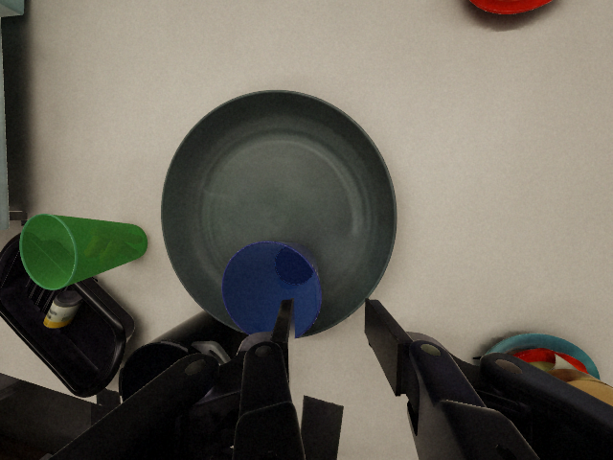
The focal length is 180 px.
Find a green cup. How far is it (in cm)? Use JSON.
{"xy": [69, 260], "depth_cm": 22.2}
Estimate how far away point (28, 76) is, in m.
0.277
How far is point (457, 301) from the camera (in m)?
0.194
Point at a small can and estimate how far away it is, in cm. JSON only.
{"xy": [63, 312], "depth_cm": 26.9}
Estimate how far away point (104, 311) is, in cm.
24.6
